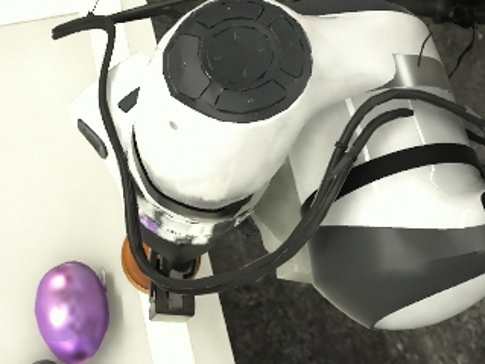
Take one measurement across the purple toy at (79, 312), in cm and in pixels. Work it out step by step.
Physical span ~ 6.1 cm
Endpoints: (34, 312), (109, 312)
Span in the image = 109 - 34 = 75 px
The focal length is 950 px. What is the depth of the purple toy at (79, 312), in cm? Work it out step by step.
Distance = focal length * physical span / span in the image = 950 * 6.1 / 75 = 77.3 cm
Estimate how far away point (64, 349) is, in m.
0.766
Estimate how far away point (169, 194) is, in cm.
54.0
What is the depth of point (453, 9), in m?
1.295
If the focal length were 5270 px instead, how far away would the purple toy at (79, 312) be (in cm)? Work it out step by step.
Distance = focal length * physical span / span in the image = 5270 * 6.1 / 75 = 428.6 cm
